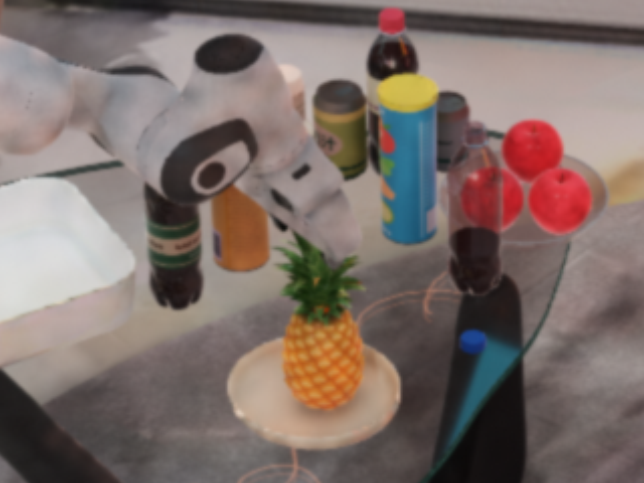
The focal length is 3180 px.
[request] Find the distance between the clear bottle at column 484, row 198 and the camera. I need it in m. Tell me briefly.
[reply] Roughly 3.65 m from the viewpoint.
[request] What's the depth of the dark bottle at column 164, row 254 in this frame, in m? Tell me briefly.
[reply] Estimated at 3.67 m.
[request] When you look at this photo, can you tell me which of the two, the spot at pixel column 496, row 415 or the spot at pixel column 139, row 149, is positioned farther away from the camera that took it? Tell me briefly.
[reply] The spot at pixel column 496, row 415, it's more distant.
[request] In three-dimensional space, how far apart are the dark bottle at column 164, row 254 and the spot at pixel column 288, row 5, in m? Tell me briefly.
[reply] Estimated: 1.41 m.
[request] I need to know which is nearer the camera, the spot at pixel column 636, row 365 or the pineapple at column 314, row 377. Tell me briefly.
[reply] The nearer one is the pineapple at column 314, row 377.
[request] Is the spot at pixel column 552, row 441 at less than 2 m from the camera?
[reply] nope
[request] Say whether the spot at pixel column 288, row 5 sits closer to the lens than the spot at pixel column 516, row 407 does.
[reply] nope
